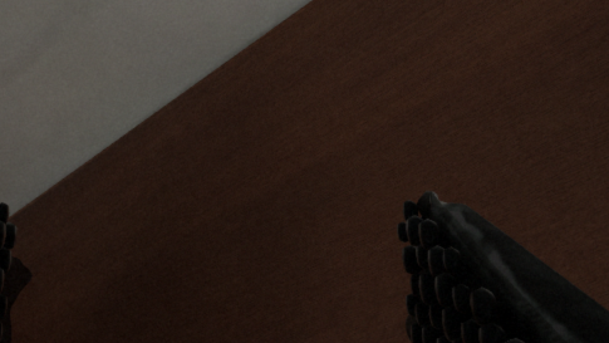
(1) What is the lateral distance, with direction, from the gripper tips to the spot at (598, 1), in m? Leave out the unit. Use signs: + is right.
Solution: 0.205
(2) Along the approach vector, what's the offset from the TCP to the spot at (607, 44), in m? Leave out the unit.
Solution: 0.265
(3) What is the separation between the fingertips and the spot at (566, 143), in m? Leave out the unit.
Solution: 0.330
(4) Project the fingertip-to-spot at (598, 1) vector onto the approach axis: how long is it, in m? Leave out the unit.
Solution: 0.292
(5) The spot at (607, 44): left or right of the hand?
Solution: right
